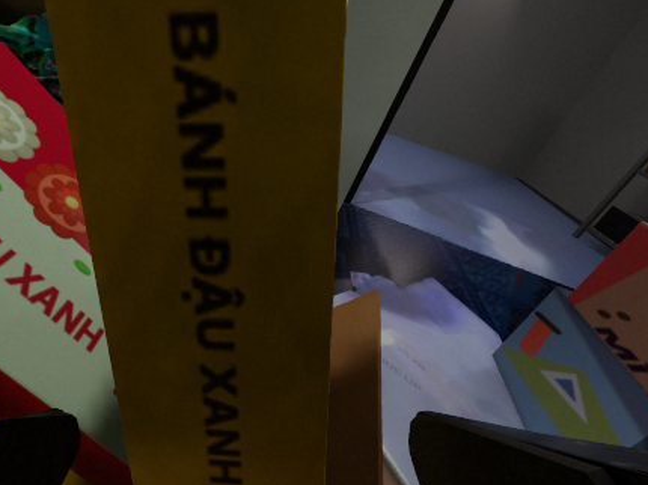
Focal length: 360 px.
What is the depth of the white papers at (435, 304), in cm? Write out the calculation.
Real size ≈ 46.9 cm
Edges: (351, 271), (487, 325)
Size in the image = √((487 − 351)² + (325 − 271)²) = 146 px
Depth = focal length × real size / size in the image = 360 × 46.9 / 146 = 115.6 cm
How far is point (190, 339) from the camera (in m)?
0.080
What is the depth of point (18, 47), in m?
0.424
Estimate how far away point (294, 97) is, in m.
0.063
